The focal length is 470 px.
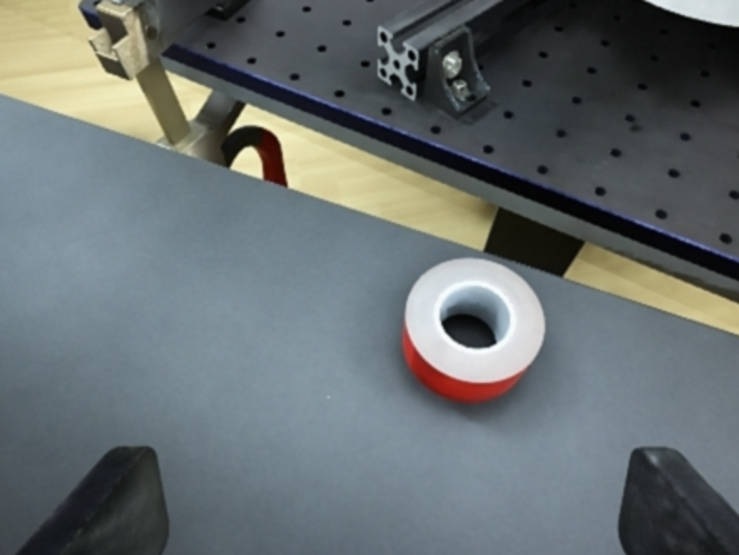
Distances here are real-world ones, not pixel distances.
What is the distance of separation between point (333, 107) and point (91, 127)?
131 millimetres

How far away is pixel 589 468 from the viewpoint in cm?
16.6

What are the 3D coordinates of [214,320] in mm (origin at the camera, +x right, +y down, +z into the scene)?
(-66, 18, 202)

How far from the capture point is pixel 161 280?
8.40 inches

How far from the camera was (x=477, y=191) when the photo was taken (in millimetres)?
274

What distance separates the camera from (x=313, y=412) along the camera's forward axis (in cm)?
18.0

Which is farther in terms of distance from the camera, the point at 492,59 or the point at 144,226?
the point at 492,59

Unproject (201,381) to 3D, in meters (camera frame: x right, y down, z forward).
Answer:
(-0.067, 0.042, 0.188)

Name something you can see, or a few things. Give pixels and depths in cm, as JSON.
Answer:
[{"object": "red tape roll", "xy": [422, 336], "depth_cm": 16.9}]

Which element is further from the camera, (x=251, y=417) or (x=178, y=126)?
(x=178, y=126)

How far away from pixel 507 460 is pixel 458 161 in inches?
5.98

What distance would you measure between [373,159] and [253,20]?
0.96 meters

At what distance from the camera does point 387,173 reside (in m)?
1.23

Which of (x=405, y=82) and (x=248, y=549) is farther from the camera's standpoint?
(x=405, y=82)

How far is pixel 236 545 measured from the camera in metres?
0.16

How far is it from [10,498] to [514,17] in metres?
0.34

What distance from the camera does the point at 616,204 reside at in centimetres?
22.7

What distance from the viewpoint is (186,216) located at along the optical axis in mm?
232
